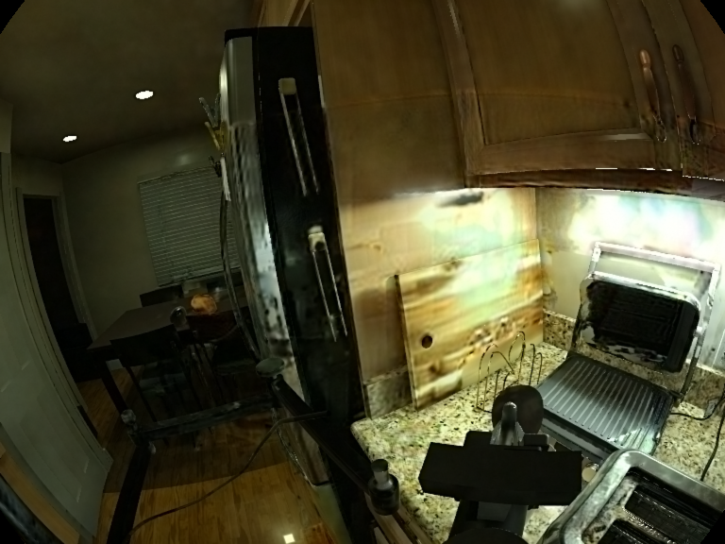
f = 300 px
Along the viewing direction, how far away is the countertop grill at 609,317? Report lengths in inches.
18.9

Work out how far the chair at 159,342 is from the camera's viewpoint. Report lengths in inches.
57.4

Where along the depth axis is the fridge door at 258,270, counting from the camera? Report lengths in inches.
19.9

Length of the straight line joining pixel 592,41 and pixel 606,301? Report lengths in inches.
19.1

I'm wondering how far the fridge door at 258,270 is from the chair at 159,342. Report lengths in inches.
57.6

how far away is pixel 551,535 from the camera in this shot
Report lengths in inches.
6.0

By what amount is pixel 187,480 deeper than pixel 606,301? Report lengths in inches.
31.5

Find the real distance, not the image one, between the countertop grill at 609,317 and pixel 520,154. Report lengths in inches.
15.5

